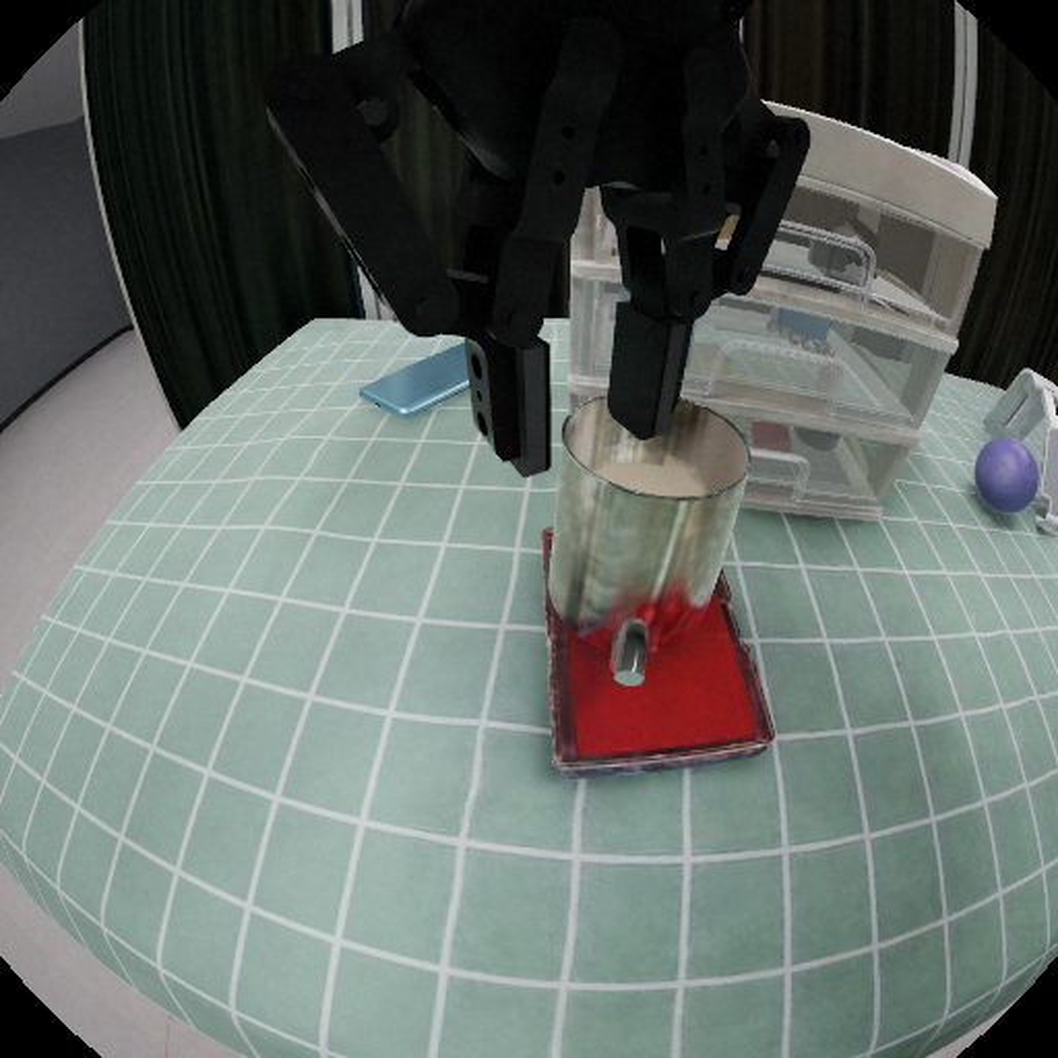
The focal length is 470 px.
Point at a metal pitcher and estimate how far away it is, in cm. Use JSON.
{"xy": [610, 486], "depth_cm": 13.1}
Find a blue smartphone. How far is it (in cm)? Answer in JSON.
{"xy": [408, 391], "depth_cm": 35.2}
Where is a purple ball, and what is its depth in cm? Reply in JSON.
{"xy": [1009, 488], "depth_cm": 22.1}
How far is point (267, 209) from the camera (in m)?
0.453
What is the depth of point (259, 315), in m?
0.576
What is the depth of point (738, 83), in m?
0.066
